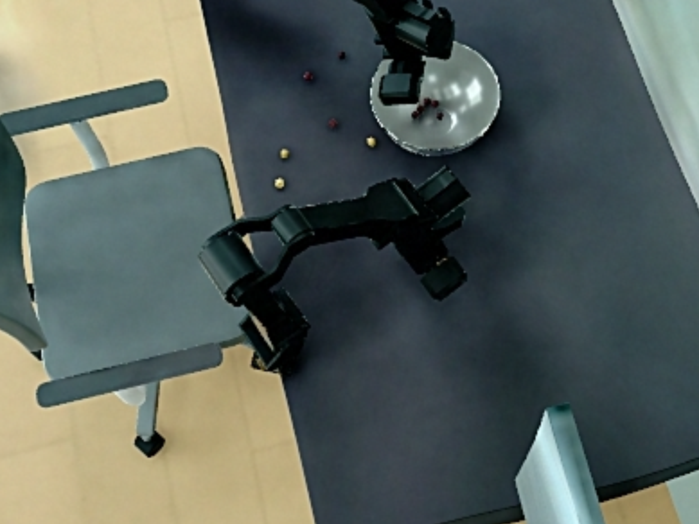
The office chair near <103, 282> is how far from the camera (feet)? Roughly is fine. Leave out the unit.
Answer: 7
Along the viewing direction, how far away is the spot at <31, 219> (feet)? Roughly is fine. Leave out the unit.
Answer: 7
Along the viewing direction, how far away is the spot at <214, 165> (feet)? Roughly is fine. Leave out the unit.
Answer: 7
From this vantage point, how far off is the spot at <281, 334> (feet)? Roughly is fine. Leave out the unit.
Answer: 5
